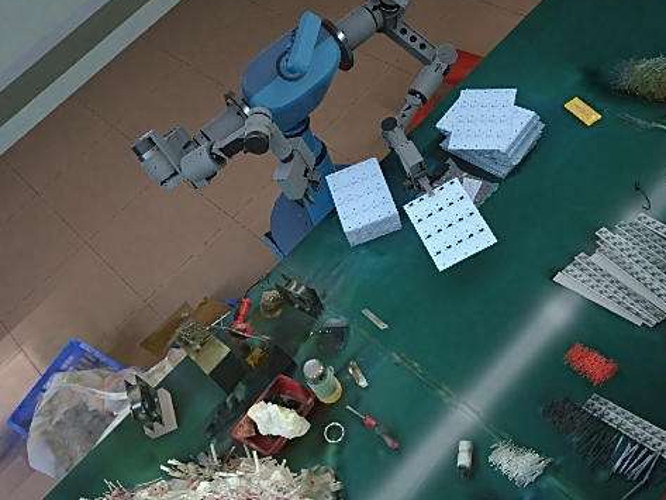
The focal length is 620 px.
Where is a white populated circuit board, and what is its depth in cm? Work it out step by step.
Position in the image: (455, 224)
Endpoints: (422, 239), (477, 208)
Apparent size = sqrt((477 - 422)**2 + (239 - 208)**2) = 63 px
Physical size ~ 16.7 cm
Depth = focal length * physical size / apparent size = 620 * 16.7 / 63 = 164.3 cm
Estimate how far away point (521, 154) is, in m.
1.832
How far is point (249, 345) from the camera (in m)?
1.811
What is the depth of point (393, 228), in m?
1.897
